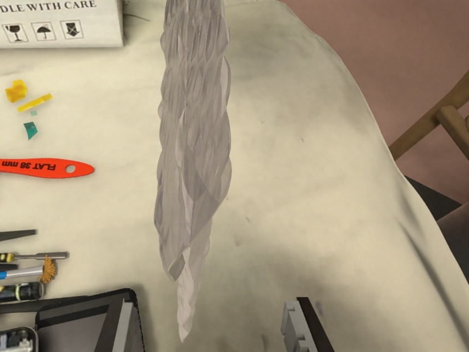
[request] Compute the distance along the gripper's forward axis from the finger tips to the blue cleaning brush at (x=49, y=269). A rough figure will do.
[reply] Looks like 14 cm.
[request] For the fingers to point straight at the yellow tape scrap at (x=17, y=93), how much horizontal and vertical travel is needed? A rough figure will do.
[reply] You'd go 19 cm left and 0 cm up.
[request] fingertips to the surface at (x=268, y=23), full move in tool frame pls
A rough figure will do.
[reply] The surface at (x=268, y=23) is 10 cm right, 7 cm up and 41 cm forward.
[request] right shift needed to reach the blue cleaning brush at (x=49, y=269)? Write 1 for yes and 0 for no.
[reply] 0
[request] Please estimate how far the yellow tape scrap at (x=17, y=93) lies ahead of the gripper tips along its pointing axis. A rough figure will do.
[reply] The yellow tape scrap at (x=17, y=93): 29 cm.
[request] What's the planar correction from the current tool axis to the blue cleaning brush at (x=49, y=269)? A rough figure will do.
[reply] The sideways and vertical offset from the gripper's axis to the blue cleaning brush at (x=49, y=269) is 12 cm left and 10 cm down.
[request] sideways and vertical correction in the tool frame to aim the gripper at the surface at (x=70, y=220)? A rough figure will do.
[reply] The sideways and vertical offset from the gripper's axis to the surface at (x=70, y=220) is 11 cm left and 8 cm down.
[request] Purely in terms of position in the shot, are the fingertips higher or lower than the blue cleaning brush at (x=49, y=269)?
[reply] In the shot, the fingertips appear lower than the blue cleaning brush at (x=49, y=269).
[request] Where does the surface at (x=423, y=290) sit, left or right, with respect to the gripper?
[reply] Pretty sure it's right.
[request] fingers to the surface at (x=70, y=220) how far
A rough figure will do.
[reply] That's about 23 cm.
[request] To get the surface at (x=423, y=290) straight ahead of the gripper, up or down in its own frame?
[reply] In the tool frame, pointing straight at the surface at (x=423, y=290) requires the gripper to move down.
